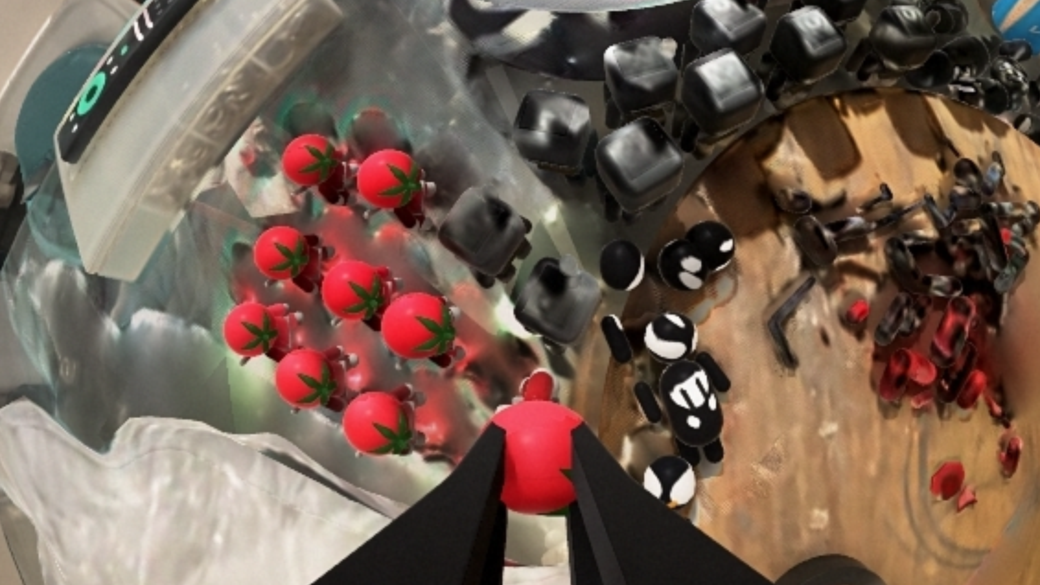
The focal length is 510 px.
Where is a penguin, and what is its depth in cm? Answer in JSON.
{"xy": [667, 344], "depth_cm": 18.2}
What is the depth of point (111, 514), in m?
0.166
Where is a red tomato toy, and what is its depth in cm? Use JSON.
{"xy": [525, 477], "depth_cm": 9.7}
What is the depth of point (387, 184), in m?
0.191
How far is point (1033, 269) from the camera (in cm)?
17.3
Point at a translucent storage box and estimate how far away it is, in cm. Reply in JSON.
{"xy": [282, 0], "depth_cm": 21.8}
